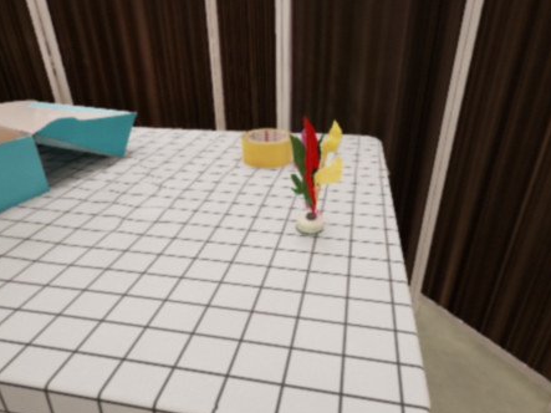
which farther the spot at (529,116) vs the yellow tape roll at (255,156) - the spot at (529,116)
direct distance the spot at (100,13)–the yellow tape roll at (255,156) - 743 mm
camera proximity the spot at (412,248) vs the spot at (386,142) - the spot at (386,142)
point-to-point distance the spot at (412,248)–the spot at (178,9) - 1122 mm
the spot at (162,338) camera range - 348 mm
closer: the spot at (178,9) or the spot at (348,70) - the spot at (348,70)
